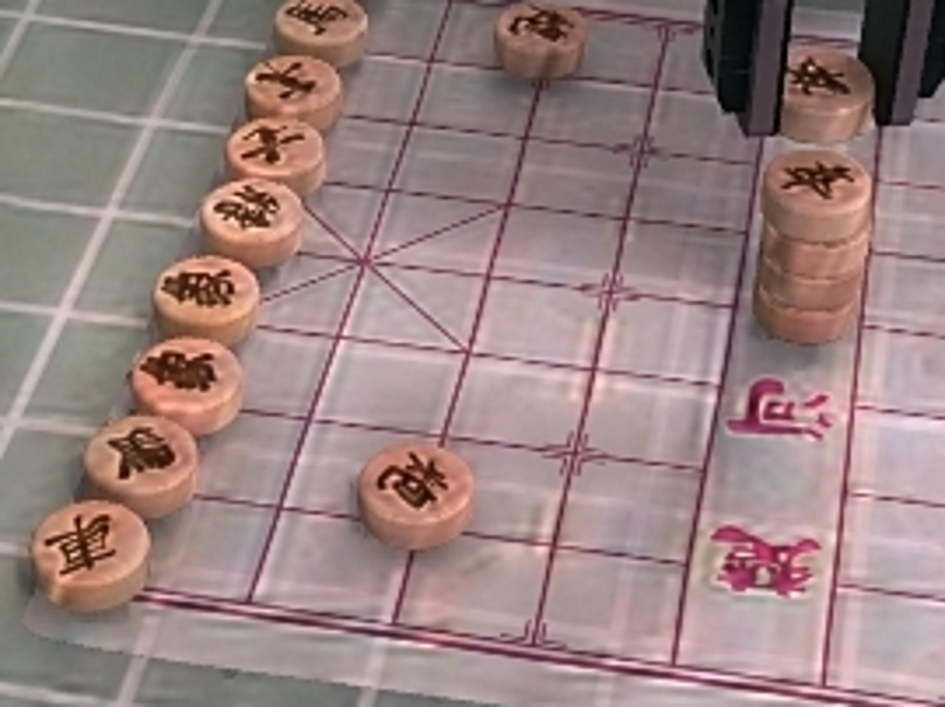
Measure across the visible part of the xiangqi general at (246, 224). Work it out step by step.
True span ≈ 2.5 cm
Edge pixels: (200, 224), (304, 224)
Span in pixels = 304 − 200 = 104 px
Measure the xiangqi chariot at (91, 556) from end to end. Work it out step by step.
True span ≈ 2.4 cm
Edge pixels: (32, 556), (150, 556)
Span in pixels = 150 − 32 = 118 px
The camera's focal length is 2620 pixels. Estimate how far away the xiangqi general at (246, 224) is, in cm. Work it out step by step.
Depth = focal length × true span / span in pixels = 2620 × 2.5 / 104 = 63.0 cm
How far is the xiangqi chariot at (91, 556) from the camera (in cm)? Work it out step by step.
Depth = focal length × true span / span in pixels = 2620 × 2.4 / 118 = 53.3 cm
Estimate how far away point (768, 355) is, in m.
0.62
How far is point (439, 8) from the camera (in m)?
0.73
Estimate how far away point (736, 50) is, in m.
0.55
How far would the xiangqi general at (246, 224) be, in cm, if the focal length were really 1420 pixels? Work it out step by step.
Depth = focal length × true span / span in pixels = 1420 × 2.5 / 104 = 34.1 cm
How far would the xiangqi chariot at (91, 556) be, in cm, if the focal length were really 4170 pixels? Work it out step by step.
Depth = focal length × true span / span in pixels = 4170 × 2.4 / 118 = 84.8 cm
